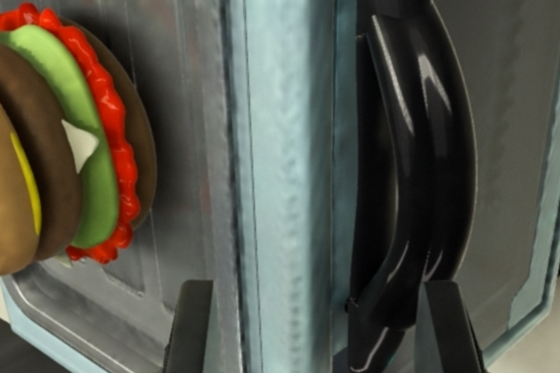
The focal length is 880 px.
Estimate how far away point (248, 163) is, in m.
0.238
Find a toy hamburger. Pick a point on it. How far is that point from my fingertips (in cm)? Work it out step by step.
Where the fingertips would meet: pixel (319, 317), depth ≈ 17.7 cm
Toy hamburger: pixel (65, 163), depth ≈ 24.2 cm
Ahead = object depth − fingertip depth = 24.2 − 17.7 = 6.5 cm
Right of the fingertips ≈ -6.8 cm
Down from the fingertips ≈ -4.0 cm
Straight-line distance = √(ahead² + right² + down²) = √(6.5² + (-6.8)² + (-4.0)²) = 10.2 cm
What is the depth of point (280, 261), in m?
0.247
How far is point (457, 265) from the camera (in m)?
0.227
